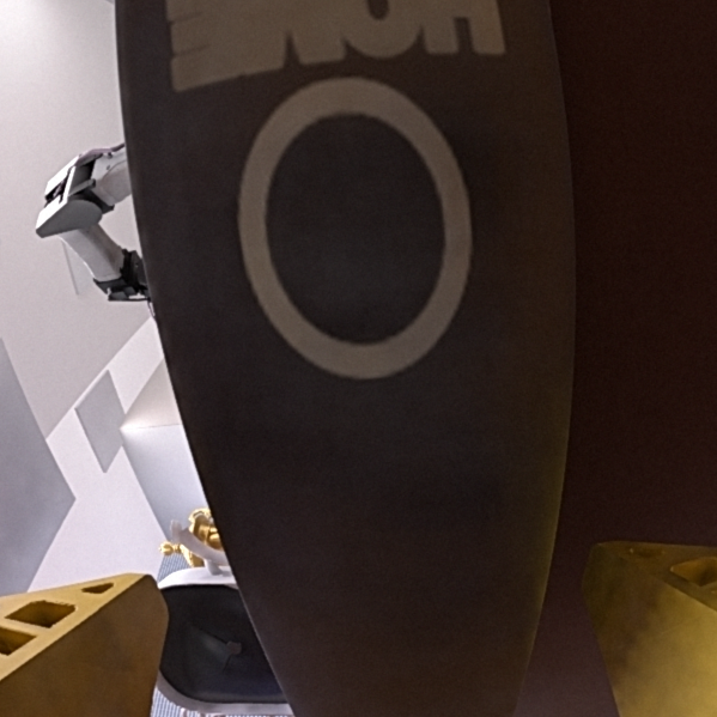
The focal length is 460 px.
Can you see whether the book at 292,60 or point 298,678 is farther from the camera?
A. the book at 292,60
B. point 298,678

B

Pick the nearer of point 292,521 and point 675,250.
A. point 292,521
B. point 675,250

A

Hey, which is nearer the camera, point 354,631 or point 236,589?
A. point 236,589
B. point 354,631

B

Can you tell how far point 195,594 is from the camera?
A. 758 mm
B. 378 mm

B

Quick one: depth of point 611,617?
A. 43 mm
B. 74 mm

B

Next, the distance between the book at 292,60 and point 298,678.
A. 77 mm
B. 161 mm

A

